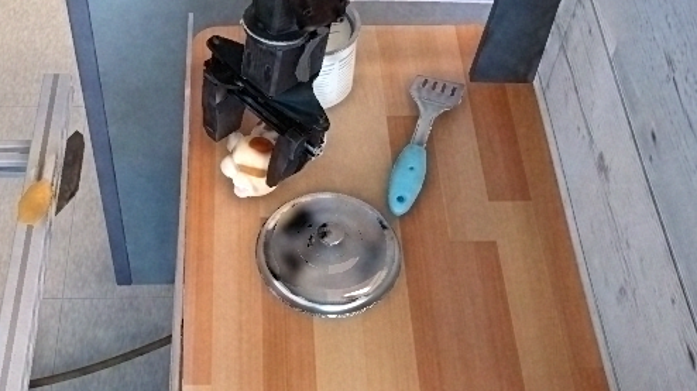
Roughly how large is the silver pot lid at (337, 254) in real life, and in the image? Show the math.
Physical size ~ 9.0 cm
Edge pixels: (255, 254), (401, 254)
Size in pixels = 401 - 255 = 146 px
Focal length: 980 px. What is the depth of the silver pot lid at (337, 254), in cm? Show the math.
Depth = focal length * physical size / size in pixels = 980 * 9.0 / 146 = 60.4 cm
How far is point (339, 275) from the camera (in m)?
0.586
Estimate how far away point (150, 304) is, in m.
1.179
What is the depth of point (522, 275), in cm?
60.0
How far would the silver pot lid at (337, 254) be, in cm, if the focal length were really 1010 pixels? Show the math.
Depth = focal length * physical size / size in pixels = 1010 * 9.0 / 146 = 62.3 cm
